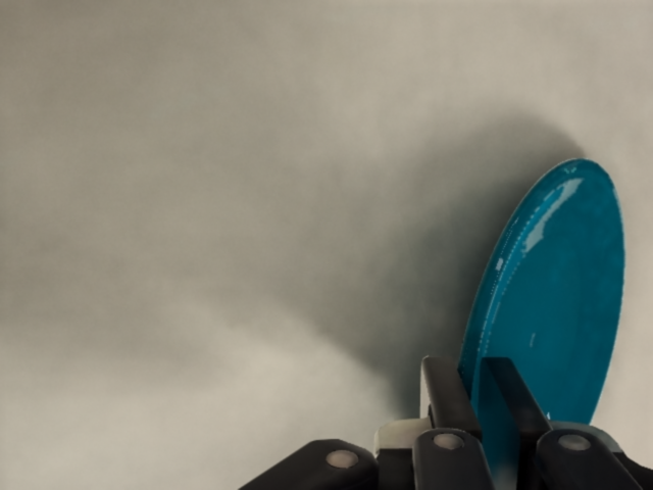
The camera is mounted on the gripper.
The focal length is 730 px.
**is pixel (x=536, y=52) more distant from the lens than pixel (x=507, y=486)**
yes

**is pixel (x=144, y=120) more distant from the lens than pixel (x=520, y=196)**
no

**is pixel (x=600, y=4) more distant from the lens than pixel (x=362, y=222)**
yes

